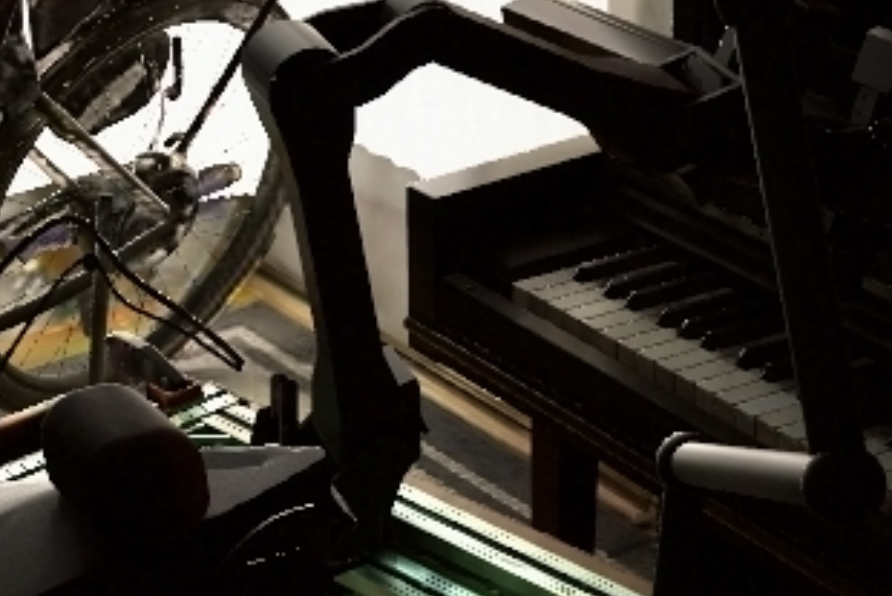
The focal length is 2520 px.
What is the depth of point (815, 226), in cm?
115.9
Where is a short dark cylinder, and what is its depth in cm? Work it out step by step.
Pixel: (133, 444)
Edges: (76, 512), (169, 419)
Apparent span = sqrt((169 - 76)^2 + (512 - 419)^2) = 132 px
Real span ≈ 7.4 cm
Distance = focal length * real span / apparent span = 2520 * 7.4 / 132 = 141.3 cm
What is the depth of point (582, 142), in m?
2.288
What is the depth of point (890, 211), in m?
1.641
